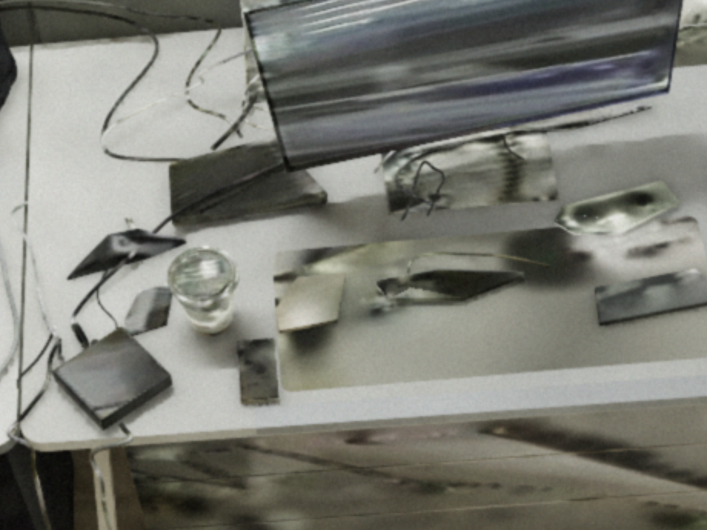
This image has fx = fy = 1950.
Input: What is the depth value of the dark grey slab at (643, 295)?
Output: 2.85 metres
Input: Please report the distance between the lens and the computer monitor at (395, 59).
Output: 2.75 metres
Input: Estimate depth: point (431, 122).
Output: 2.88 metres
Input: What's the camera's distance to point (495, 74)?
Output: 2.83 metres
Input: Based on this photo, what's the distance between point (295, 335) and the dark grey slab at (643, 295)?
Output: 0.51 metres
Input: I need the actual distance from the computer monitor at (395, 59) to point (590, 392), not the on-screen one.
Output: 0.55 metres
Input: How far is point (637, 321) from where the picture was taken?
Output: 2.83 metres
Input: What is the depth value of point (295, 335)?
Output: 2.84 metres
